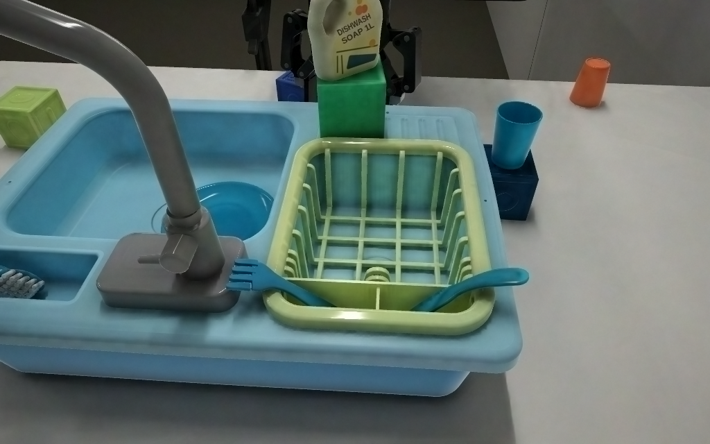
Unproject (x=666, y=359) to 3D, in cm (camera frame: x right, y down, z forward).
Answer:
(24.1, 10.6, 37.9)

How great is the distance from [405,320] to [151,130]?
0.17 meters

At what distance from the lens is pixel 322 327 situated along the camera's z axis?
284 millimetres

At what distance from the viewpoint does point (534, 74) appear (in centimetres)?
186.0

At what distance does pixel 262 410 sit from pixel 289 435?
0.090 feet

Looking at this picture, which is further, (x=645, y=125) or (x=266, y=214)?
(x=645, y=125)

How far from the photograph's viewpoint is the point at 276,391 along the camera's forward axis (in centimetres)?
35.9

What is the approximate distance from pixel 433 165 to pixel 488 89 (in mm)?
334

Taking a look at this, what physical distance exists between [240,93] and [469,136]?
1.243 feet

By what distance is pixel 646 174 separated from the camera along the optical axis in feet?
1.80

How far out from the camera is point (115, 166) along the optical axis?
49.1 cm

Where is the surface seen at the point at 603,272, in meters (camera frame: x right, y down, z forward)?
(0.224, 0.046, 0.442)

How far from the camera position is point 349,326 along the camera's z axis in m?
0.28

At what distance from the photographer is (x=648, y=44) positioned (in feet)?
3.36

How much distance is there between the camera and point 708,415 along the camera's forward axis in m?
0.35

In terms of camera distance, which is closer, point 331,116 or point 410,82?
point 331,116

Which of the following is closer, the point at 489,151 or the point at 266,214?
the point at 266,214
